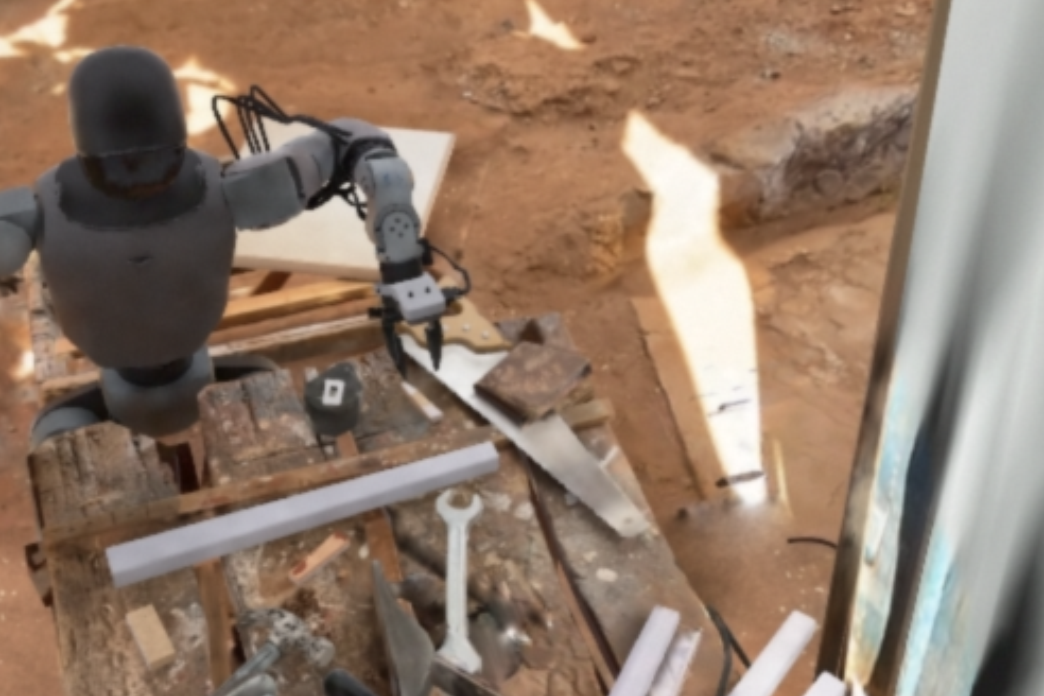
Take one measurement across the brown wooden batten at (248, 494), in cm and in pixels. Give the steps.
Physical size ~ 52.1 cm
Opposite edges: (42, 543), (504, 434)
Apparent size = sqrt((504 - 42)**2 + (543 - 434)**2) = 475 px
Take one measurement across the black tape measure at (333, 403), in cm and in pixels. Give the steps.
Physical size ~ 8.9 cm
Opposite edges: (333, 364), (333, 436)
Apparent size = 436 - 364 = 72 px
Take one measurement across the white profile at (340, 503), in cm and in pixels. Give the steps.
Physical size ~ 43.7 cm
Opposite edges: (110, 568), (498, 459)
Apparent size = sqrt((498 - 110)**2 + (568 - 459)**2) = 403 px
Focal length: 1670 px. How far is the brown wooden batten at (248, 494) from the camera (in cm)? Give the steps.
Distance = focal length * physical size / apparent size = 1670 * 52.1 / 475 = 183.2 cm
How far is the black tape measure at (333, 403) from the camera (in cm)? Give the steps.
Distance = focal length * physical size / apparent size = 1670 * 8.9 / 72 = 206.4 cm
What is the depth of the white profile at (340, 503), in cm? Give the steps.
Distance = focal length * physical size / apparent size = 1670 * 43.7 / 403 = 181.1 cm
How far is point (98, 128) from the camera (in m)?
1.642
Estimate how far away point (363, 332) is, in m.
2.609
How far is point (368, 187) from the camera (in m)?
1.933
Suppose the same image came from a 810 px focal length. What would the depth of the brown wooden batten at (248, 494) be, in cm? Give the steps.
Distance = focal length * physical size / apparent size = 810 * 52.1 / 475 = 88.8 cm
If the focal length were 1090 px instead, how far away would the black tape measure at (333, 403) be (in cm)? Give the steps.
Distance = focal length * physical size / apparent size = 1090 * 8.9 / 72 = 134.7 cm
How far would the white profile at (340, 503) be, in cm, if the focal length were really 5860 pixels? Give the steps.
Distance = focal length * physical size / apparent size = 5860 * 43.7 / 403 = 635.4 cm
